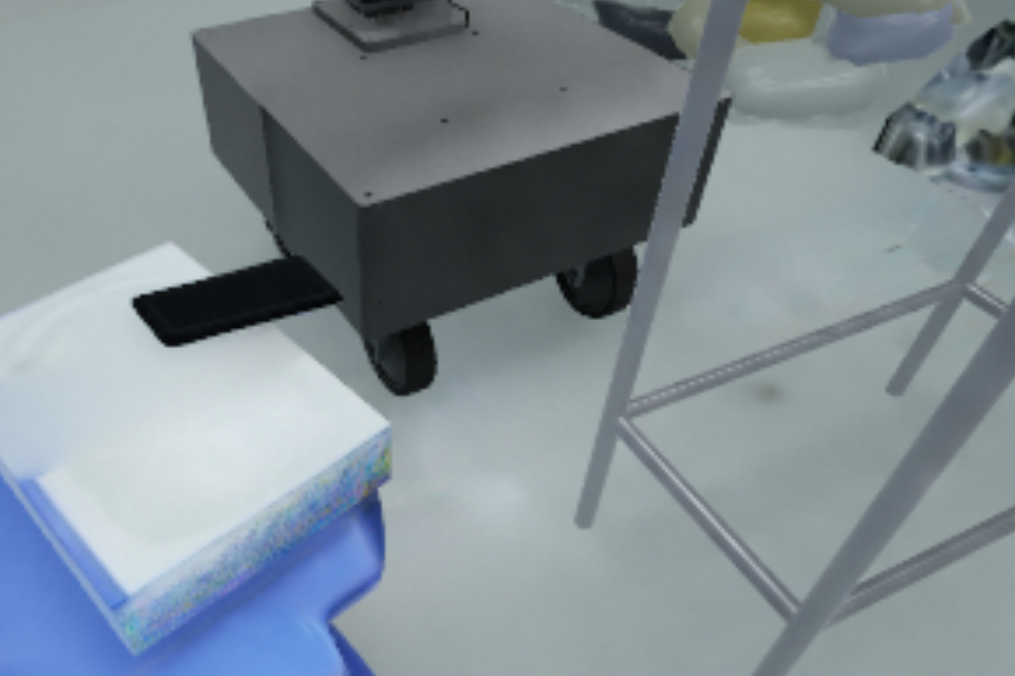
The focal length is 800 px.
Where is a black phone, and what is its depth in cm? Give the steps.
Position in the image: (215, 306)
Endpoints: (144, 324), (325, 277)
Size in the image = √((325 − 144)² + (324 − 277)²) = 187 px
Physical size ≈ 14.0 cm
Distance from the camera = focal length × physical size ÷ size in the image = 800 × 14.0 ÷ 187 = 59.9 cm
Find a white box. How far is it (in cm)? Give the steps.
Position in the image: (138, 418)
Endpoints: (26, 507), (275, 329)
Size in the image = √((275 − 26)² + (507 − 329)²) = 306 px
Physical size ≈ 20.9 cm
Distance from the camera = focal length × physical size ÷ size in the image = 800 × 20.9 ÷ 306 = 54.6 cm
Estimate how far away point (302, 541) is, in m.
0.545
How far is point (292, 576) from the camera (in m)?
0.525
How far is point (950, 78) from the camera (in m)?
1.625
